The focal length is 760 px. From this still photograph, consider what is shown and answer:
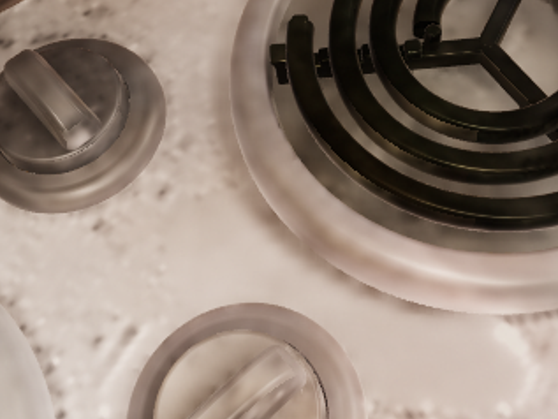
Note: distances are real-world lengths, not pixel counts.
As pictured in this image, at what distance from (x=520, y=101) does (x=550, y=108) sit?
14 millimetres

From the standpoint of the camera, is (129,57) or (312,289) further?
(129,57)

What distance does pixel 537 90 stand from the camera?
0.607ft

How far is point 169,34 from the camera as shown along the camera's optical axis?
221mm

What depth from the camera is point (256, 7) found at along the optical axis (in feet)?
0.681

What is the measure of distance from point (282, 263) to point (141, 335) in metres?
0.038

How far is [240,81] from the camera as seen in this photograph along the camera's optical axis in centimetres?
19.9

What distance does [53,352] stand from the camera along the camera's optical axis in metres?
0.186

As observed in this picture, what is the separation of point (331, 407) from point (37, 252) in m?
0.085

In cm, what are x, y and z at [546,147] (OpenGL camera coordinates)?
(6.1, 1.4, -17.2)

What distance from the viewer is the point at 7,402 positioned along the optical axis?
17.1 centimetres

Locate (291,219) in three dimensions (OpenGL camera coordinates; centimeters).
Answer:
(0.3, -0.2, -18.5)

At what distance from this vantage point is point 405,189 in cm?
17.2

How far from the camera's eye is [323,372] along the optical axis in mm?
170

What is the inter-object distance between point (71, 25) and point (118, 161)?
0.054 meters

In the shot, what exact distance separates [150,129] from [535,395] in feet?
0.379

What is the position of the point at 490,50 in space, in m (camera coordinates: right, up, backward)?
(0.054, 0.041, -0.191)

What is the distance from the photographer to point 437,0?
7.54 inches

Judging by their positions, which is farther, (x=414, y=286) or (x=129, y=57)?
(x=129, y=57)

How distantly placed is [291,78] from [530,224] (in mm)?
67
